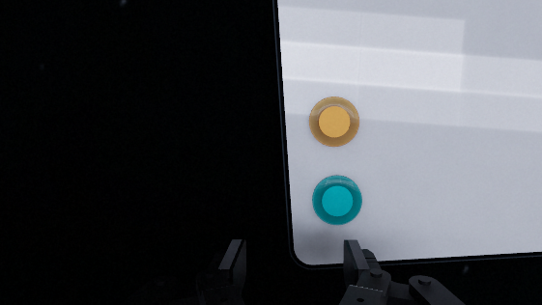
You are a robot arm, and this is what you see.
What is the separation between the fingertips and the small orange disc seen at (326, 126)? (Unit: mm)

75 mm

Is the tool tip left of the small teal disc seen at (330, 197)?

yes

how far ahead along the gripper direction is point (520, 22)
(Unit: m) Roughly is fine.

0.03 m

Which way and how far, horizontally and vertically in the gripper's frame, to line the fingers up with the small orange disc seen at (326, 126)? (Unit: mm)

18 mm to the right and 68 mm up

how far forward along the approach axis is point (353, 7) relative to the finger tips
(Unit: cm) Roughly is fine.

3 cm

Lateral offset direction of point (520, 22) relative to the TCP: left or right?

right

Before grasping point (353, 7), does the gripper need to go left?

no

